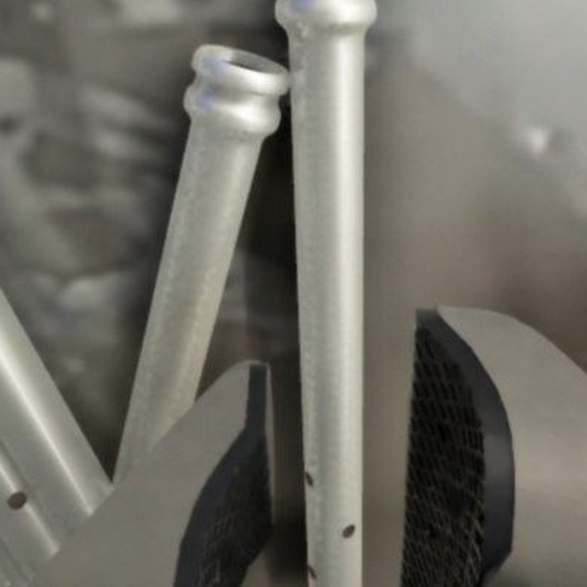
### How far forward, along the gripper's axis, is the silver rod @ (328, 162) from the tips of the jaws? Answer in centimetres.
1.4 centimeters.

